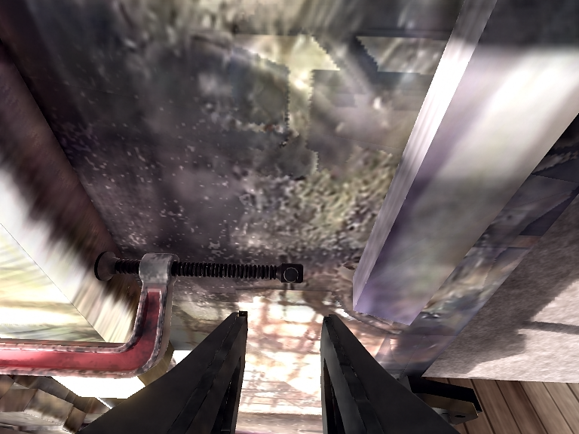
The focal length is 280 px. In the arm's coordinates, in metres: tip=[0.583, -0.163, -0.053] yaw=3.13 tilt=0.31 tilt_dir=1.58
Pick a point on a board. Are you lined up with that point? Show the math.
Board: at (474, 127)
Going straight down, the gripper lands at: (286, 277)
Gap right in the image ≈ 0.064 m
Gap up in the image ≈ 0.054 m
Image right, in the arm's axes = (cos(yaw), sin(yaw)) = (cos(3.13), sin(3.13)) = (-1.000, 0.012)
Image up, in the arm's axes = (-sin(yaw), cos(yaw)) = (-0.012, -1.000)
Move = gap right × image right + gap up × image up = 0.064 × (-1.000, 0.012) + 0.054 × (-0.012, -1.000) = (-0.065, -0.053) m
Target = tip + move = (0.583, -0.163) + (-0.065, -0.053) = (0.518, -0.216) m
Distance to move = √((-0.065)² + (-0.053)²) = 0.084 m
Lined up (within 0.02 m)? 0.084 ≥ 0.02, so no
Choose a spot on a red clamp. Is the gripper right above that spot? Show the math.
Red clamp: at (111, 365)
Going straight down, the gripper lands at: (286, 277)
Gap right in the image ≈ -0.095 m
Gap up in the image ≈ -0.074 m
Image right, in the arm's axes = (cos(yaw), sin(yaw)) = (cos(3.13), sin(3.13)) = (-1.000, 0.012)
Image up, in the arm's axes = (-sin(yaw), cos(yaw)) = (-0.012, -1.000)
Move = gap right × image right + gap up × image up = -0.095 × (-1.000, 0.012) + (-0.074) × (-0.012, -1.000) = (0.096, 0.073) m
Target = tip + move = (0.583, -0.163) + (0.096, 0.073) = (0.679, -0.090) m
Distance to move = √(0.096² + 0.073²) = 0.121 m
Lined up (within 0.02 m)? 0.121 ≥ 0.02, so no
